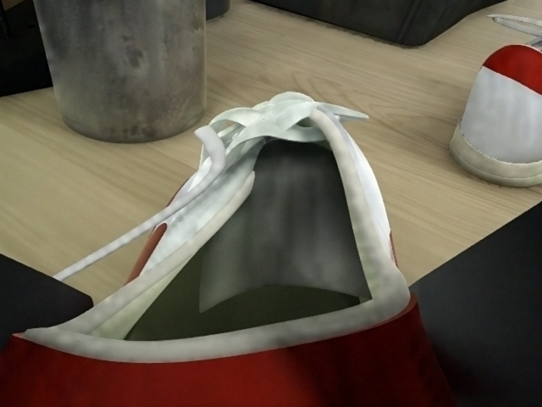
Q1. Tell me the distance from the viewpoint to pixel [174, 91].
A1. 28.5 cm

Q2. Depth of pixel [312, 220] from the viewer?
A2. 10.7 cm

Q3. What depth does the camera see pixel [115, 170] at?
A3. 27.2 cm

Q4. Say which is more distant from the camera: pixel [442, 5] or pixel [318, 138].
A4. pixel [442, 5]

